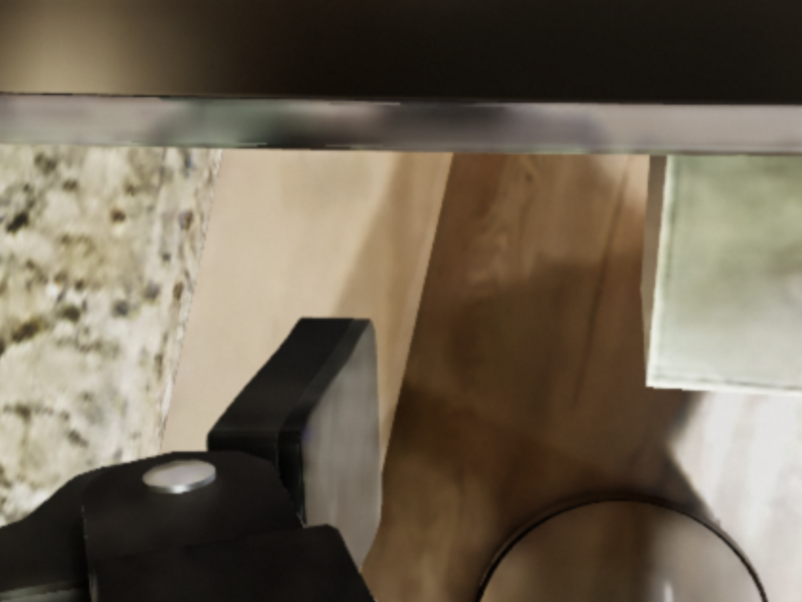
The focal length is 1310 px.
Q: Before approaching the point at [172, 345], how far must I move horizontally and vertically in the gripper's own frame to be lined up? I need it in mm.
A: The in-plane displacement from the gripper axis to the point at [172, 345] amounts to 143 millimetres left and 85 millimetres down.
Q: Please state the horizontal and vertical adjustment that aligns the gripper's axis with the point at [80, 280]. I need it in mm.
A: It's 168 millimetres left and 60 millimetres down in the gripper's frame.
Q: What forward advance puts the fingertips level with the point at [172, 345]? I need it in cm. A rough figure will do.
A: 29 centimetres from the fingertips.
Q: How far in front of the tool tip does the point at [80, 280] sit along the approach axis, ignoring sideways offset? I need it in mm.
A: Looks like 281 millimetres.
